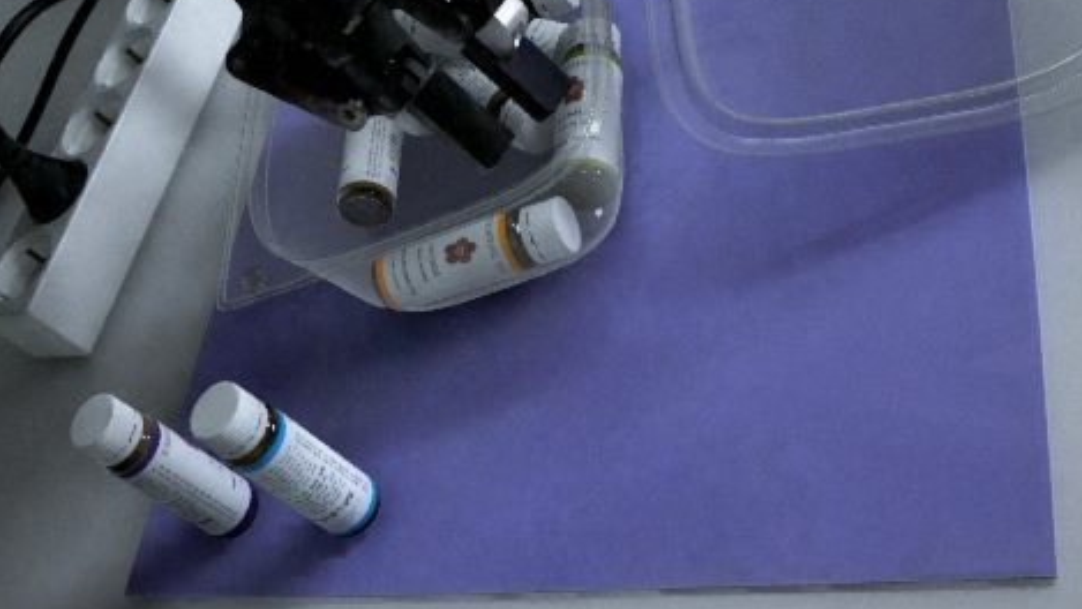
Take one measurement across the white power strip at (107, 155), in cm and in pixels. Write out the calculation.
Actual size ≈ 6.0 cm
Endpoints: (62, 132), (165, 184)
Size in pixels = sqrt((165 - 62)^2 + (184 - 132)^2) = 115 px
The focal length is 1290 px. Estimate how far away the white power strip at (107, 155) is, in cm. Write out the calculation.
Distance from the camera = focal length * actual size / size in pixels = 1290 * 6.0 / 115 = 67.3 cm
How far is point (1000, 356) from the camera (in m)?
0.353
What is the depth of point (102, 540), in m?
0.530
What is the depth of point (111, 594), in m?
0.509
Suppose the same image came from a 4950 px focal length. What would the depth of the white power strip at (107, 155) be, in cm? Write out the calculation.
Distance from the camera = focal length * actual size / size in pixels = 4950 * 6.0 / 115 = 258.3 cm
